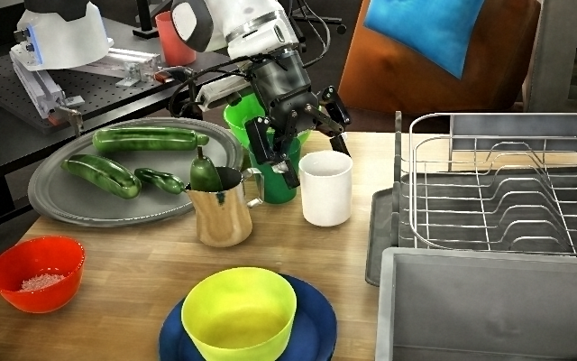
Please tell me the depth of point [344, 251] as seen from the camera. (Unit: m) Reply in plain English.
Looking through the camera, point [344, 251] is about 0.835 metres away.
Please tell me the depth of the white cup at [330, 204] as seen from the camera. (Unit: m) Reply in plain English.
Looking through the camera, the white cup at [330, 204] is about 0.858 metres away.
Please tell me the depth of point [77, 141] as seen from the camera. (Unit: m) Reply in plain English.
Looking through the camera, point [77, 141] is about 1.129 metres away.
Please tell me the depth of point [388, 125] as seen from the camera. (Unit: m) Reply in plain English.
Looking through the camera, point [388, 125] is about 2.798 metres away.
